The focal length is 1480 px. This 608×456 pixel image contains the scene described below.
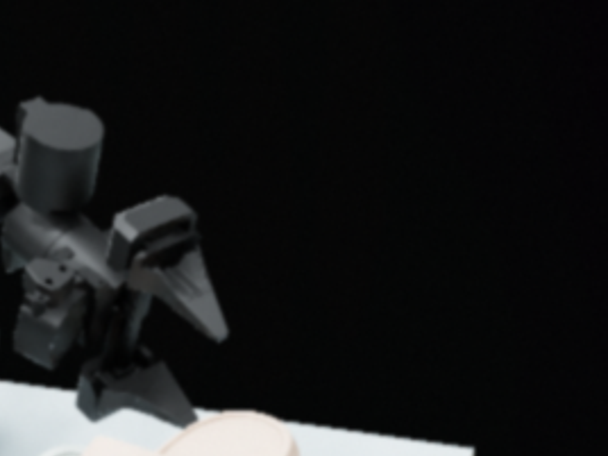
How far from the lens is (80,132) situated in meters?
1.046

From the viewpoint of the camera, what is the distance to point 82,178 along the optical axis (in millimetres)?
1051

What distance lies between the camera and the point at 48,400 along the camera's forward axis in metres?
1.397

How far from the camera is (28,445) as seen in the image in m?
1.328

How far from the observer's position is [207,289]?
1.018 m

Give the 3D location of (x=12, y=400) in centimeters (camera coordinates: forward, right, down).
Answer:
(139.9, -28.0, 16.5)

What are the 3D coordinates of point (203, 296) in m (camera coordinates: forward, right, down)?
(1.012, -0.069, 0.047)

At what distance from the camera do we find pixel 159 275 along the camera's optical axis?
1.003 metres

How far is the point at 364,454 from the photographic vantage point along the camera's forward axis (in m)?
1.305

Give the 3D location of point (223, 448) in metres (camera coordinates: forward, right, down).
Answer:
(0.971, -0.053, 0.145)

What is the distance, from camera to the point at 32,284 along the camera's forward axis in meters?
1.007

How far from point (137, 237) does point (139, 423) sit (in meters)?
0.410

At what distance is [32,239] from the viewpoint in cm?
108.0
